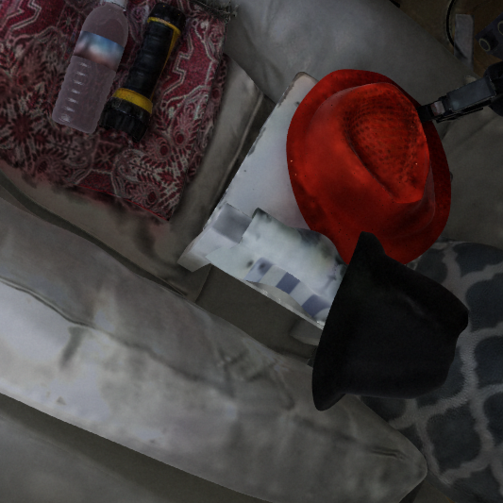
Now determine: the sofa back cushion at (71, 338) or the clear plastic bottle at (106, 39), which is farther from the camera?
The clear plastic bottle.
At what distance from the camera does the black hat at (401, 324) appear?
About 696 mm.
